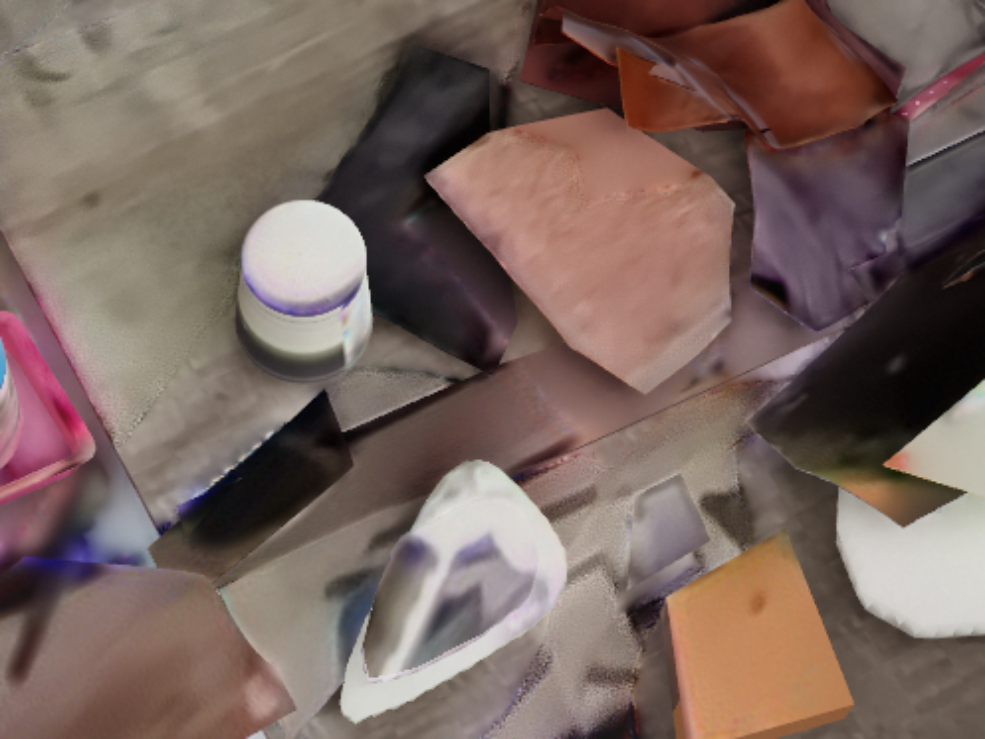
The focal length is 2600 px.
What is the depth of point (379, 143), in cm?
161.0
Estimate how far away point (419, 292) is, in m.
1.57
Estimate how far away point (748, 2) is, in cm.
165.4
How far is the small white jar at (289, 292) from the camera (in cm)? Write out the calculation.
True size: about 7.5 cm
Edges: (238, 292), (368, 292)
Size in the image = 368 - 238 = 130 px
Depth = focal length * true size / size in the image = 2600 * 7.5 / 130 = 150.0 cm
